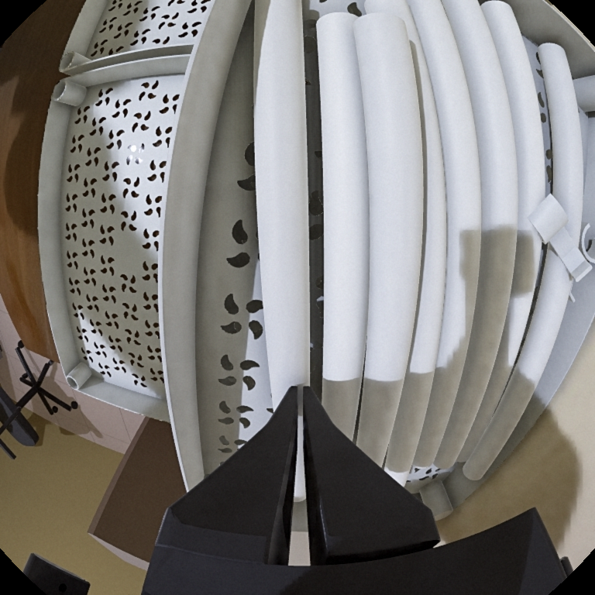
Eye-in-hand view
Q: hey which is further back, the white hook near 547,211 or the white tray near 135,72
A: The white tray is the farther one.
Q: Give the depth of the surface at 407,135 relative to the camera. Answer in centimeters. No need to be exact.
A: It's about 6 cm away.
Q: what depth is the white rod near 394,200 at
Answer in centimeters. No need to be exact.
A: It's 7 cm away.
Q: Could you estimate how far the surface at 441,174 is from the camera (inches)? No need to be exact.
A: About 3 in from the camera.
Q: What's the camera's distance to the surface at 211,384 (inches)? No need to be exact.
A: I'd say 5 in.
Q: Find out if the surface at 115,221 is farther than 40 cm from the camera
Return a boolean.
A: false
